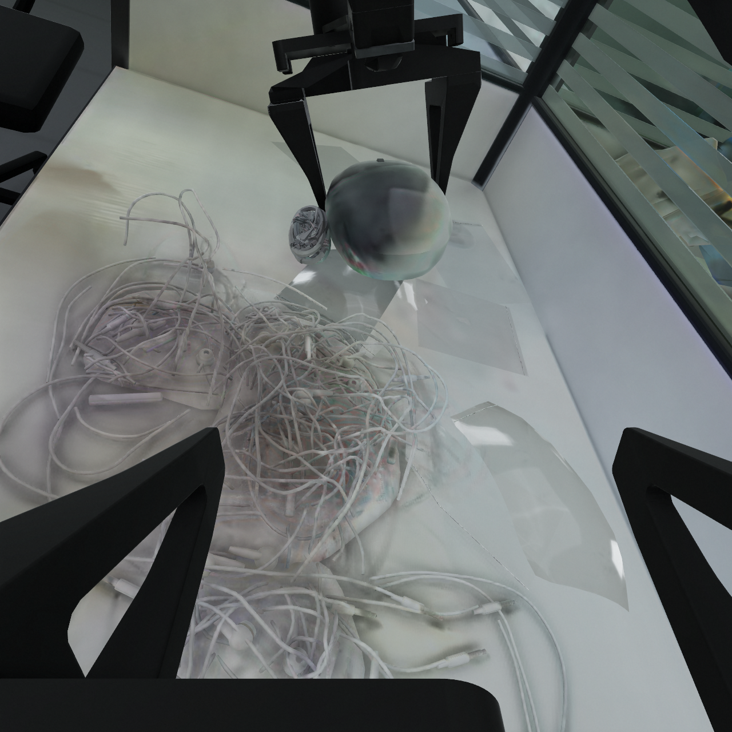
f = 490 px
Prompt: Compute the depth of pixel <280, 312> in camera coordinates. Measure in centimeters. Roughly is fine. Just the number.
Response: 39

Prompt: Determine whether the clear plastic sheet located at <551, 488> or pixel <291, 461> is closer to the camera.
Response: pixel <291, 461>

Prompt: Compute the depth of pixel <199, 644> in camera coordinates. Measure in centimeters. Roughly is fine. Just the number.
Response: 24

